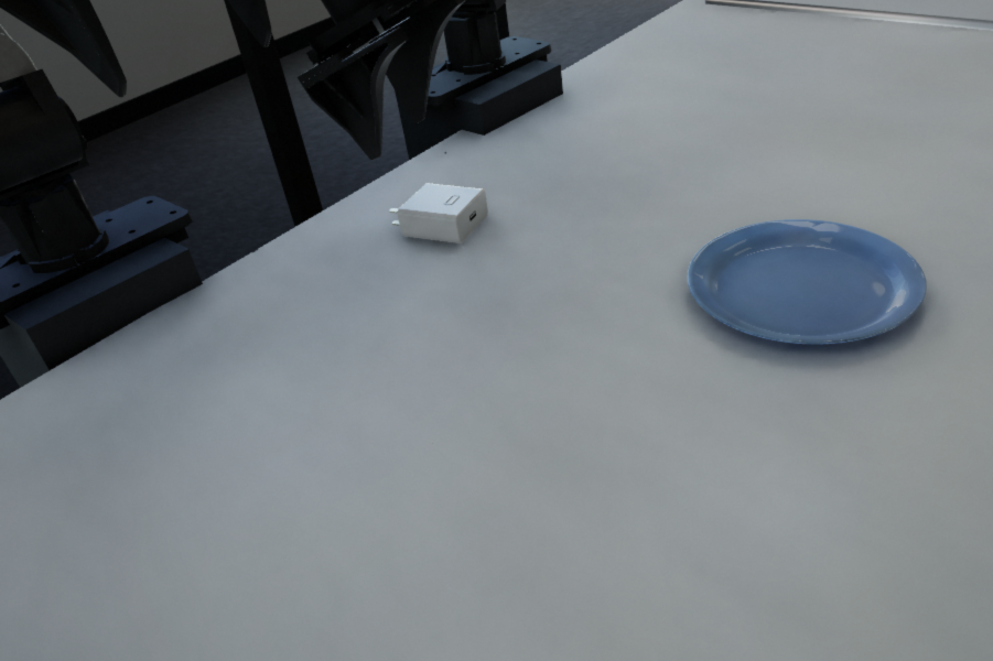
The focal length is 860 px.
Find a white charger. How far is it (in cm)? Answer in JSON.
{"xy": [441, 213], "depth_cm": 75.5}
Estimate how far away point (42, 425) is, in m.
0.611
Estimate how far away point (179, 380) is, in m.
0.640
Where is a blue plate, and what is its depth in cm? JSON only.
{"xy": [798, 260], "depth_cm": 69.2}
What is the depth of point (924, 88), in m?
0.953
